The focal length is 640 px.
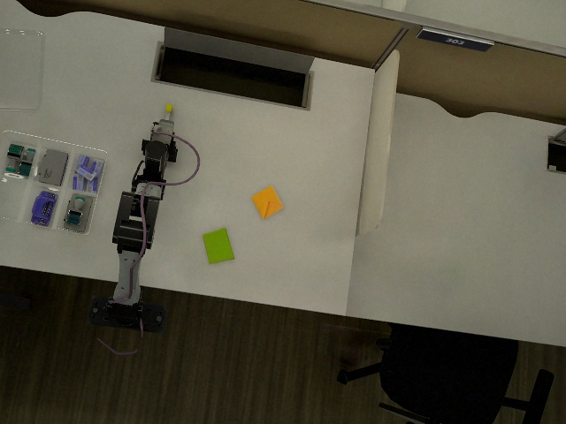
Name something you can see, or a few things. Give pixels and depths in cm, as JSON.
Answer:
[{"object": "cable hatch lid", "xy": [209, 46], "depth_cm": 194.0}, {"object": "clear organizer tray", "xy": [11, 190], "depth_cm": 181.2}, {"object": "purple hole punch", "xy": [42, 206], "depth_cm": 179.0}, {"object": "teal stamp", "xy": [73, 220], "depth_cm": 179.3}]

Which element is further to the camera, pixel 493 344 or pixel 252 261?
pixel 493 344

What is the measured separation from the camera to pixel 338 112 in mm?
2029

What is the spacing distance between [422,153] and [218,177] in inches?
29.05

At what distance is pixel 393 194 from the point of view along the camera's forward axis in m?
2.160

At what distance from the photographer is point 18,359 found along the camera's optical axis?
2.524 m

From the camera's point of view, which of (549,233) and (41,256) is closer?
(41,256)

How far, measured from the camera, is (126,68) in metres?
1.937

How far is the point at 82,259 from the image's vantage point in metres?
1.814

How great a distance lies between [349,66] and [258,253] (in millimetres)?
679

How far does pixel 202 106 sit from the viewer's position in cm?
195.6

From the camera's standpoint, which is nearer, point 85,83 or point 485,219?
point 85,83

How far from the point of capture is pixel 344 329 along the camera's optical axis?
2.769m

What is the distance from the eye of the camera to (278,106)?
199.8 centimetres

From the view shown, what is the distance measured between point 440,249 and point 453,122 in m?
0.458

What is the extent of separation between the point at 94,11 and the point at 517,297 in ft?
5.510

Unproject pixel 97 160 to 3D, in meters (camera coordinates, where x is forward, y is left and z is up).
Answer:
(1.855, 0.539, 0.150)

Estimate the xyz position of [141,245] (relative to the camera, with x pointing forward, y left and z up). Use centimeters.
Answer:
(150.3, 33.4, -7.8)
